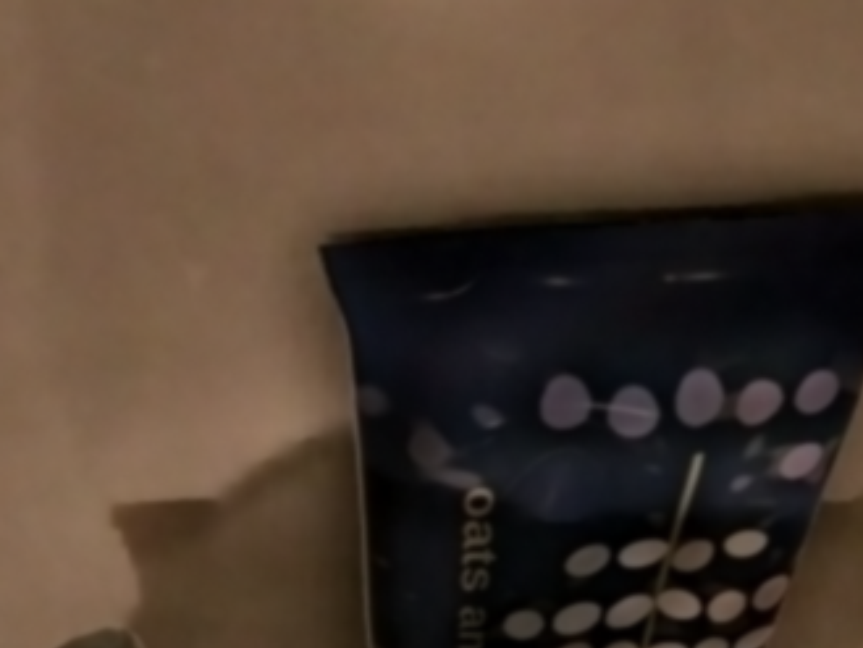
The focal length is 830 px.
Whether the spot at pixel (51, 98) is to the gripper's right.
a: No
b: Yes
a

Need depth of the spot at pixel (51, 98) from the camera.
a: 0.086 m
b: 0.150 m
a

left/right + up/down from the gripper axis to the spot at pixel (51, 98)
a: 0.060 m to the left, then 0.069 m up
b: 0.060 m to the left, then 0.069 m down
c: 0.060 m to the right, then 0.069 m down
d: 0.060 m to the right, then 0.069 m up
a

